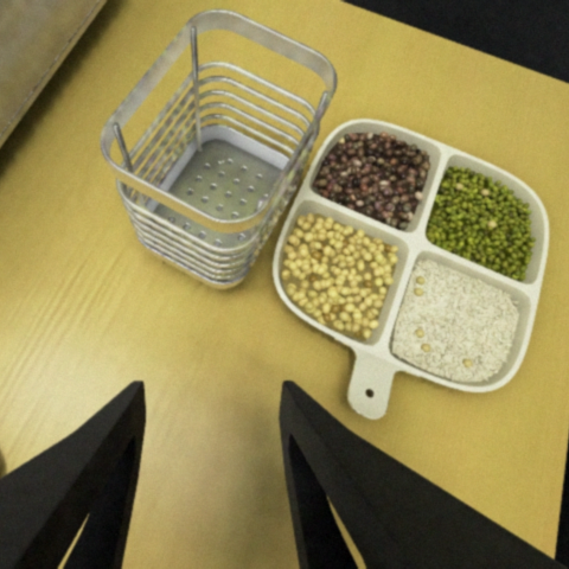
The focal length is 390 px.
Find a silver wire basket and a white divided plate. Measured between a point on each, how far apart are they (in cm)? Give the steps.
Silver wire basket: pixel (204, 205), depth ~ 25.6 cm
White divided plate: pixel (413, 240), depth ~ 25.1 cm
Gap across the image ~ 13.6 cm
Depth gap = 25.6 - 25.1 = 0.5 cm
Distance = sqrt(gap across the image**2 + depth gap**2) = sqrt(13.6**2 + 0.5**2) = 13.6 cm
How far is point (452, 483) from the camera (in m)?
0.23
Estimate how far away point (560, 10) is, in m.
0.38
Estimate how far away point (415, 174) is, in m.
0.27
